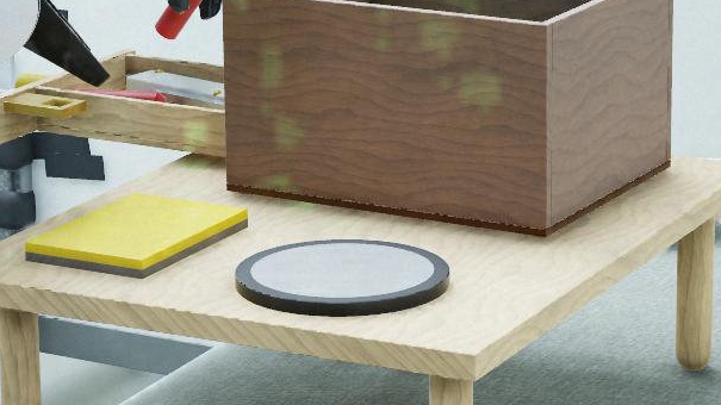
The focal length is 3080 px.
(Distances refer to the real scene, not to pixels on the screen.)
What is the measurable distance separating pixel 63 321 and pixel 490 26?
1176 mm

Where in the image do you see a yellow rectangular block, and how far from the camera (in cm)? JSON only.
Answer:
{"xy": [145, 250], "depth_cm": 104.8}

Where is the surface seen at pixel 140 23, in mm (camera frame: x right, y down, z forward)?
(-151, -123, 2109)

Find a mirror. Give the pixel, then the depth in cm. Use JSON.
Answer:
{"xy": [348, 273], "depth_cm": 102.7}

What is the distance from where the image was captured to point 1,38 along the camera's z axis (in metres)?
1.021

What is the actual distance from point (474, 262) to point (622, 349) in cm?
17.3

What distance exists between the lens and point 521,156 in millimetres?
1073

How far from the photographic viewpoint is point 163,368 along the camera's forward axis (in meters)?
2.170

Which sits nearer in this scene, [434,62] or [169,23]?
[434,62]

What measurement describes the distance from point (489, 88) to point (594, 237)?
0.211ft

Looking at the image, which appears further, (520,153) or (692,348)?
(692,348)

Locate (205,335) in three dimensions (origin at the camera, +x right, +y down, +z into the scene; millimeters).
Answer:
(-51, 43, 1005)

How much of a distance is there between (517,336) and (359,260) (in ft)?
0.254

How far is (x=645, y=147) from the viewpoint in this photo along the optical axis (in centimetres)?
114.2

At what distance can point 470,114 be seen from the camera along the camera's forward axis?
108.0 centimetres

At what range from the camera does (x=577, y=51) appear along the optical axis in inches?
42.51

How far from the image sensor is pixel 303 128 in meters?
1.116

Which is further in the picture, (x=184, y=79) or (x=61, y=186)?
(x=61, y=186)

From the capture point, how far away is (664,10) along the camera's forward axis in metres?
1.141
